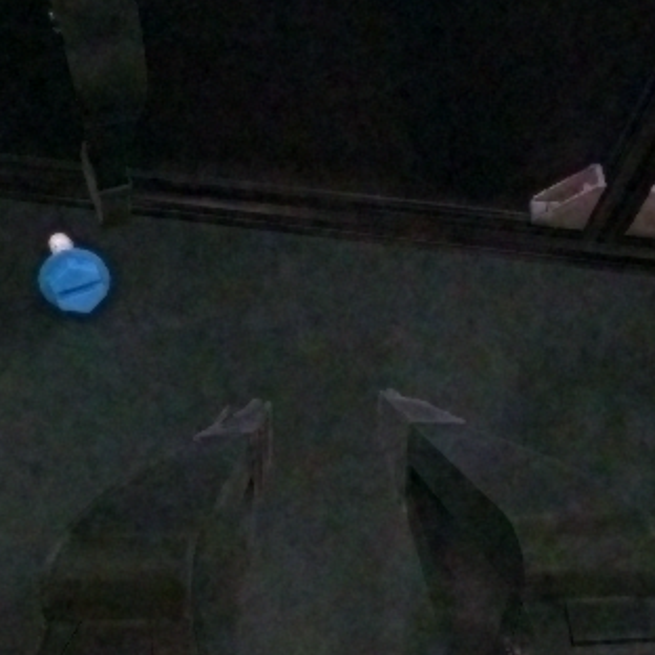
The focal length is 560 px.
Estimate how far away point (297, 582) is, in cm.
22.1
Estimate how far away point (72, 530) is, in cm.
7.6
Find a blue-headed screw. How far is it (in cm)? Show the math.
Location: (82, 278)
Opposite edges: (54, 304), (88, 252)
Size in the image = √((88 − 54)² + (304 − 252)²) = 62 px
True size ≈ 3.1 cm
Distance from the camera = focal length × true size / size in the image = 560 × 3.1 / 62 = 28.0 cm
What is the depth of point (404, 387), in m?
0.275
